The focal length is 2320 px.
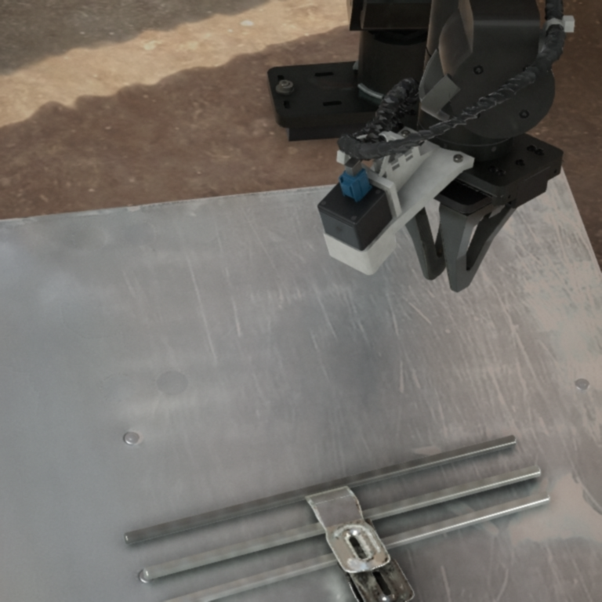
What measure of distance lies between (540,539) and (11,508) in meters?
0.328

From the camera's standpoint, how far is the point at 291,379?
1.509 metres

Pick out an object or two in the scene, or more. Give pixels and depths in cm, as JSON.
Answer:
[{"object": "metal rod", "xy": [317, 527], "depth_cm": 142.5}, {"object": "metal latch", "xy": [342, 514], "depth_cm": 142.8}]

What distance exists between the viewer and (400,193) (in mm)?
1317

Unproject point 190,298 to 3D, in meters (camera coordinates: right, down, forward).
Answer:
(-0.074, -0.002, 1.549)

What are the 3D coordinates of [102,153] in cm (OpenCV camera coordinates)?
(-15.4, -11.5, 180.3)

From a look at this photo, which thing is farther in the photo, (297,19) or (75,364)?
(297,19)

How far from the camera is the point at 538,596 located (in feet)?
4.632

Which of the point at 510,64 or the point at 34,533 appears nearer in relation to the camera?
the point at 510,64

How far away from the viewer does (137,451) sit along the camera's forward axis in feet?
4.806

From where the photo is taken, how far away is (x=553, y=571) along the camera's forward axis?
1424 mm

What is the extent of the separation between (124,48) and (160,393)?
48.4 centimetres

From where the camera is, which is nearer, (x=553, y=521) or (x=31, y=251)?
(x=553, y=521)

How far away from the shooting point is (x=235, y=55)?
190.6 centimetres

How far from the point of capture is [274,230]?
1.594 meters

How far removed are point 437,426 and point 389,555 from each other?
0.107 metres

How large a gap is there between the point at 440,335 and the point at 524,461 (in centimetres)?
11.3

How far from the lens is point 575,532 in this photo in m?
1.444
